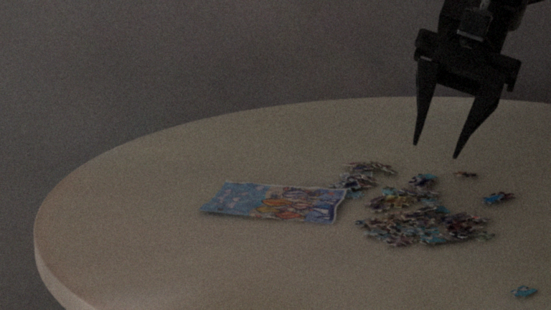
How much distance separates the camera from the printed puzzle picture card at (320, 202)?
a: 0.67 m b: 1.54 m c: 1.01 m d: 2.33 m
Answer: b: 1.54 m
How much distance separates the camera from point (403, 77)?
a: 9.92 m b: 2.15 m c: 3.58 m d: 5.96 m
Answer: b: 2.15 m
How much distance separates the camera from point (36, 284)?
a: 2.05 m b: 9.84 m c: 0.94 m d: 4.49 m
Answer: a: 2.05 m
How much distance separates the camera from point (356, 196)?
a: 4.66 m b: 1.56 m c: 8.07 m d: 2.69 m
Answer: b: 1.56 m
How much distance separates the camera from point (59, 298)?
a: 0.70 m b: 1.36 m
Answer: b: 1.36 m
